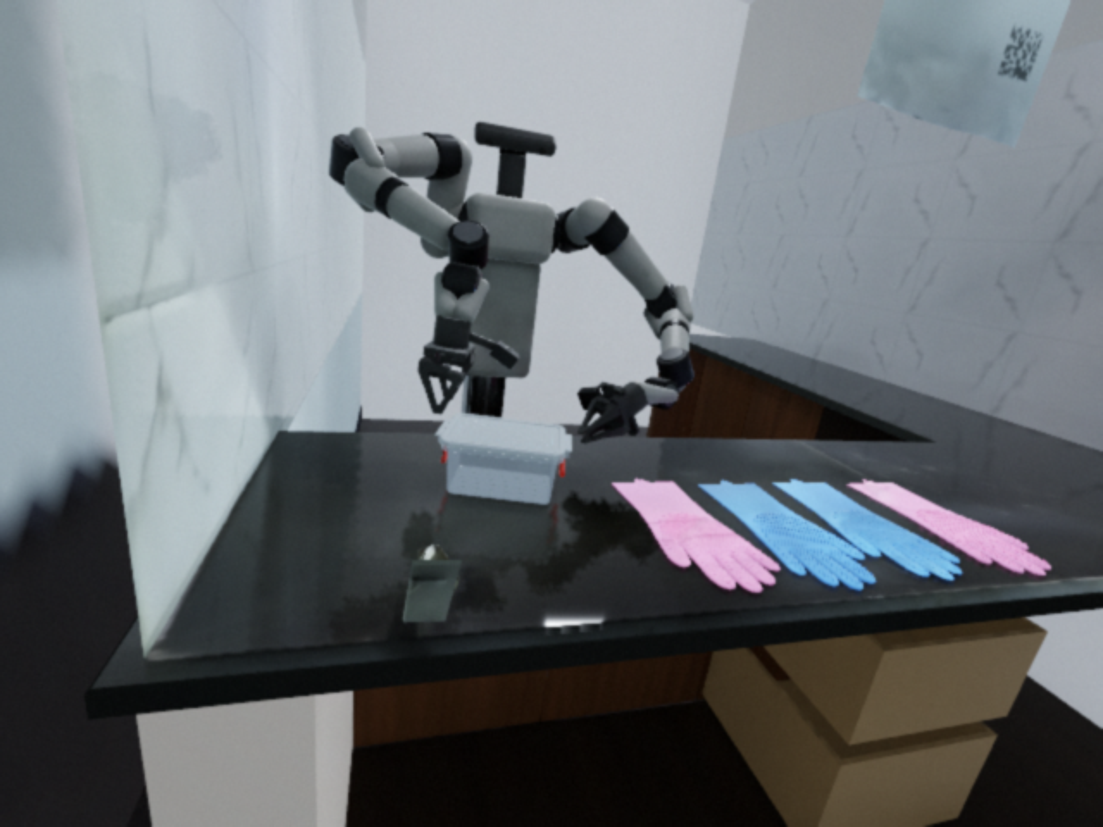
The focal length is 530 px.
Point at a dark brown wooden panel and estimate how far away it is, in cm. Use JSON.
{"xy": [717, 407], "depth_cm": 258.5}
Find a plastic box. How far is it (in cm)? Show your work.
Position in the image: (474, 466)
Opposite edges: (446, 473), (554, 478)
Apparent size = sqrt((554 - 446)^2 + (478 - 473)^2) = 108 px
True size: about 17.0 cm
Distance = focal length * true size / apparent size = 530 * 17.0 / 108 = 83.4 cm
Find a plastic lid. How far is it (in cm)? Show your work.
Position in the image: (467, 431)
Opposite edges: (439, 428), (572, 444)
Apparent size = sqrt((572 - 439)^2 + (444 - 428)^2) = 134 px
True size: about 21.9 cm
Distance = focal length * true size / apparent size = 530 * 21.9 / 134 = 86.6 cm
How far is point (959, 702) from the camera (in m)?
1.101
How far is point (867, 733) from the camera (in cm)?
105.0
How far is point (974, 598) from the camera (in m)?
0.748
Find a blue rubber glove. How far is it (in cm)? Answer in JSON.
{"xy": [831, 509], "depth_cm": 97.3}
